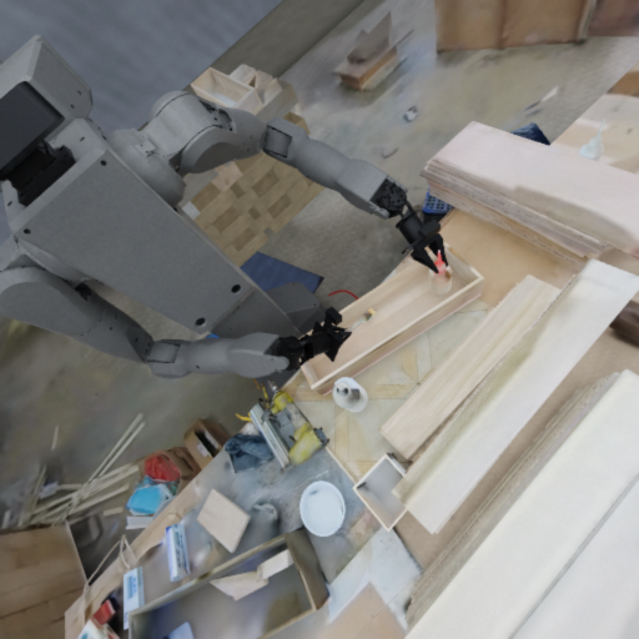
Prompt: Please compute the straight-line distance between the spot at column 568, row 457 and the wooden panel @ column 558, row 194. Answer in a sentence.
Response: That's roughly 0.632 meters.

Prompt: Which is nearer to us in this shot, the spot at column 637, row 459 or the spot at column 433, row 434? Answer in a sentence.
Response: The spot at column 637, row 459 is closest.

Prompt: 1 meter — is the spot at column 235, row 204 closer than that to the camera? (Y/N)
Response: N.

